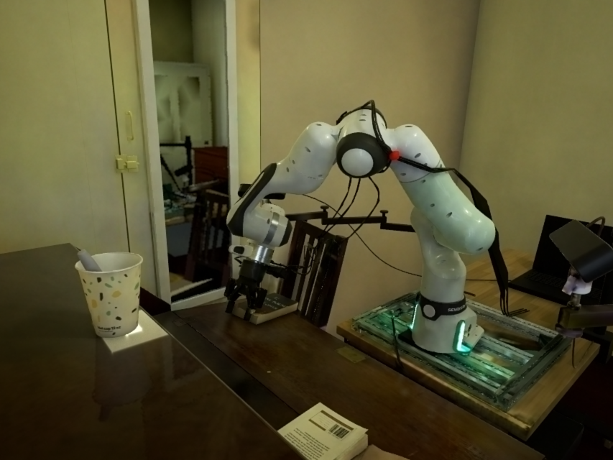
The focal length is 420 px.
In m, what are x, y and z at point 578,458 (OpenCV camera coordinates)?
(1.184, 0.995, 1.758)

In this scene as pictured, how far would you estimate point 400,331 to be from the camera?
127.0cm

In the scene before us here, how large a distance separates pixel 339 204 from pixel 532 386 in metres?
1.45

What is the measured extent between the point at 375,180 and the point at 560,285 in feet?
3.88

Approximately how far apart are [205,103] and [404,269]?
6.066 ft

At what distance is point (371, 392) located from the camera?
3.140ft

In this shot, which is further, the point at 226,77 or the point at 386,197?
the point at 386,197

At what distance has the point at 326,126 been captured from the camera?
96.8cm

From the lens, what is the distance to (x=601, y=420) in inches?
78.18

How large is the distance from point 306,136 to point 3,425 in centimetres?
73.1

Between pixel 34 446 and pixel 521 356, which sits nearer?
pixel 34 446

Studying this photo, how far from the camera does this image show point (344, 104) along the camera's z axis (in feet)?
7.11

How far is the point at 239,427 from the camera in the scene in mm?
465

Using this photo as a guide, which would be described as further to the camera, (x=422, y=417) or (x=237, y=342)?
(x=237, y=342)

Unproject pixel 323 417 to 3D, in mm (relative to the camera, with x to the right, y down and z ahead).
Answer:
(34, 363, 808)

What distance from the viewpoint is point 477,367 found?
3.512 feet

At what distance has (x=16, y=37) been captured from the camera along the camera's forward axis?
4.104 ft
